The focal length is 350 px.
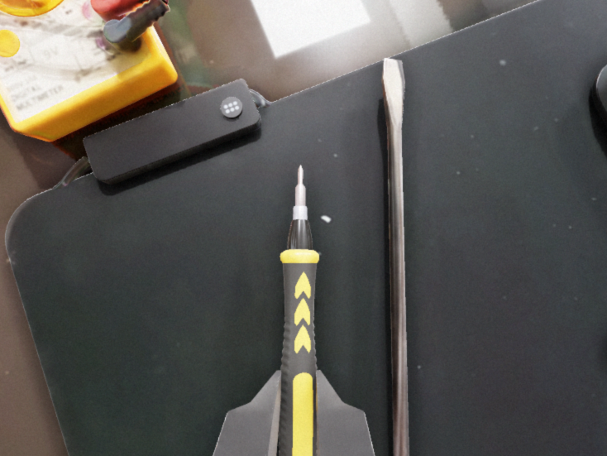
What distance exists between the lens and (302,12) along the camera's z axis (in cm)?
17.3

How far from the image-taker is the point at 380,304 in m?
0.150

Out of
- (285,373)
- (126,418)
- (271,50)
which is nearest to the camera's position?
(285,373)

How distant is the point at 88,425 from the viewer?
145mm

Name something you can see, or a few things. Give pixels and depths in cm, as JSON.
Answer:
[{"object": "long yellow handled screwdriver", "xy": [399, 406], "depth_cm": 13.2}]

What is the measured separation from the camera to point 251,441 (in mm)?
84

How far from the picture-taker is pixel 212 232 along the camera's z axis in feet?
0.507

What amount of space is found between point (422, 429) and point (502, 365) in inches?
1.71

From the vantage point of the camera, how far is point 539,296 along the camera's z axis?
14.9 centimetres

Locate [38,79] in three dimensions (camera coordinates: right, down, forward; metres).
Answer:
(-0.109, -0.062, 0.144)

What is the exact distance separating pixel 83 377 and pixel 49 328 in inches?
1.02

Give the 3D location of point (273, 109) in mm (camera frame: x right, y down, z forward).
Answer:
(-14, -55, 162)

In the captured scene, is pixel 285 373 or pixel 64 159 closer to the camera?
pixel 285 373

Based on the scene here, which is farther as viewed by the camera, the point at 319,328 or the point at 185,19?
the point at 185,19

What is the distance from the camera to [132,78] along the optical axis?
5.74 inches

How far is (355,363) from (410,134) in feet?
0.345

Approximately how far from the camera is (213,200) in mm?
156

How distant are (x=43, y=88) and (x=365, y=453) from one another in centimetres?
17.6
